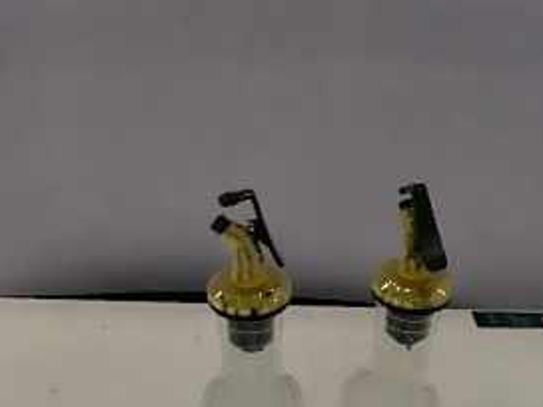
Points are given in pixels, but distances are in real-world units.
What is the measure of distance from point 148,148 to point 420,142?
0.307 meters

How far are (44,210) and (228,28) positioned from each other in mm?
328

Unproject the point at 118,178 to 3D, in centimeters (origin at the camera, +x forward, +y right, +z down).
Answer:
(64.0, -18.2, -3.2)

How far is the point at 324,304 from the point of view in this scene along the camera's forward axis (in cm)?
76.9

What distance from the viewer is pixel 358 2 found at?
53.1 cm

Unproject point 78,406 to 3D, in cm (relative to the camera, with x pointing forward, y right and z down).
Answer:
(50.7, -19.6, 20.6)

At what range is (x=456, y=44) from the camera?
0.541 meters

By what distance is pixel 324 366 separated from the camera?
1.860ft

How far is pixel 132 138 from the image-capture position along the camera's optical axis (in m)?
0.614

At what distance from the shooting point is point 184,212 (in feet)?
2.177

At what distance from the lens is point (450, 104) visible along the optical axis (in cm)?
57.1

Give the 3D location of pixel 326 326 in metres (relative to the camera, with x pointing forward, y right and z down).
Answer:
(0.630, 0.066, 0.142)

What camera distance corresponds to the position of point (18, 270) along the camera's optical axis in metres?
0.702

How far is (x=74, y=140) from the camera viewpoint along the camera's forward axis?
61.3cm
